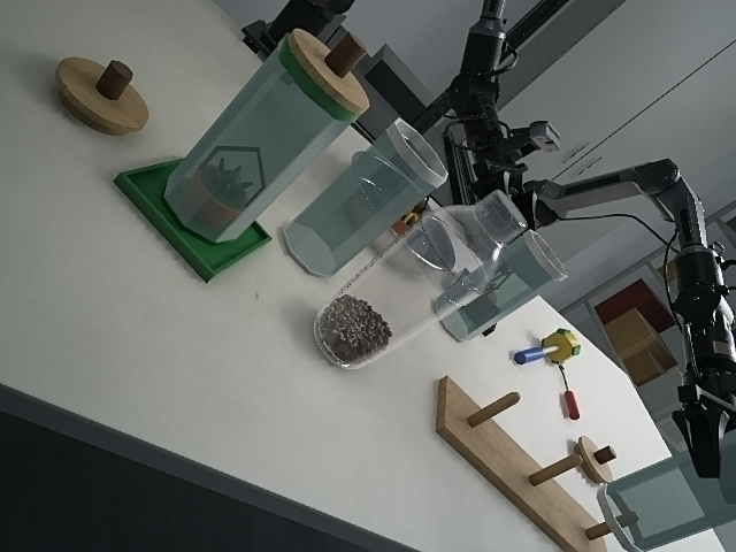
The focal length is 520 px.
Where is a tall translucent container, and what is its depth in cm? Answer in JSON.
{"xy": [263, 162], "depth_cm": 42.8}
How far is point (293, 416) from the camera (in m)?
0.44
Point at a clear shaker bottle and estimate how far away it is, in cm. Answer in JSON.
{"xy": [390, 280], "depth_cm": 46.4}
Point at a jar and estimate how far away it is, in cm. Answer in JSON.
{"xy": [316, 244], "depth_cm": 56.7}
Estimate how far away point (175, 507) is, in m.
1.12
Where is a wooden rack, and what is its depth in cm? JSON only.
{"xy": [500, 470], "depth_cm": 61.3}
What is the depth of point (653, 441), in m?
1.34
